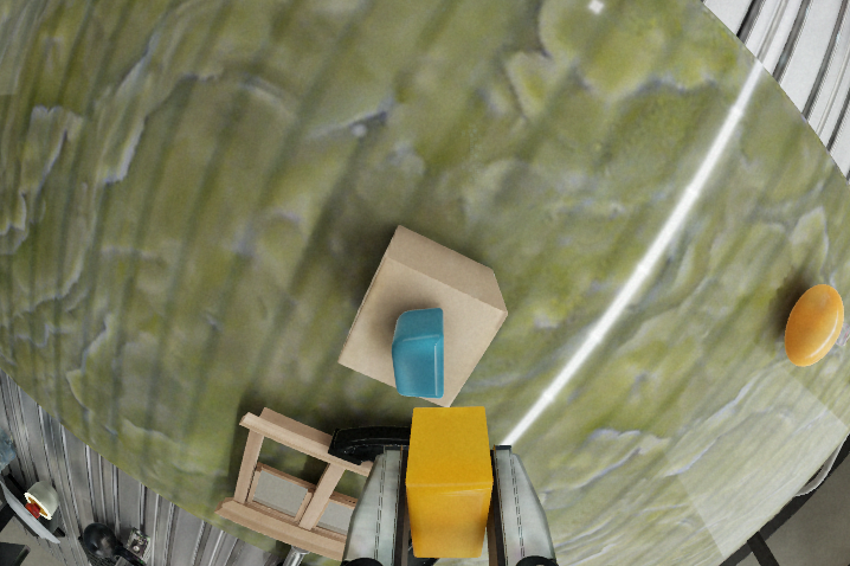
To be level with the teal toy block at pixel (416, 351), the gripper must still advance 5.3 centimeters.
Centering the claw on the wooden sliding window at pixel (320, 532) means moving it 10.8 centimeters left and 25.6 centimeters down.
Lining my fingers up with the teal toy block at pixel (416, 351) takes a sideways move of 1.1 centimeters left.
The gripper's remaining advance to be level with the wooden sliding window at pixel (320, 532) is 7.7 centimeters.
